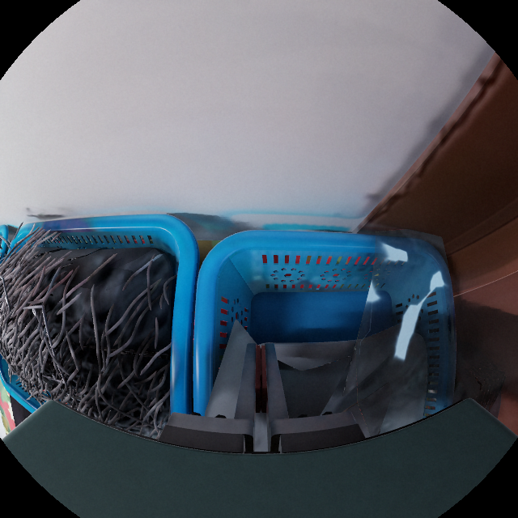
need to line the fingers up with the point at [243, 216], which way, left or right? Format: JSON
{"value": "left"}
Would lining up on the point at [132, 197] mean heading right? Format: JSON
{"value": false}
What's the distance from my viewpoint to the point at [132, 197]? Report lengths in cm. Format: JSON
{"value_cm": 15.2}
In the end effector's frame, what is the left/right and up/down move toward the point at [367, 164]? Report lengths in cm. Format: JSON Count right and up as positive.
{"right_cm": 6.9, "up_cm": 11.8}
